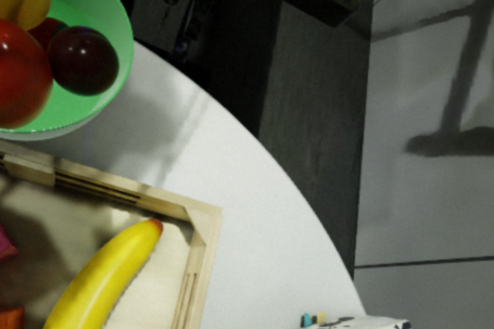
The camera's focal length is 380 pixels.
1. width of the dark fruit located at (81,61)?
My estimate is 4.9 centimeters.
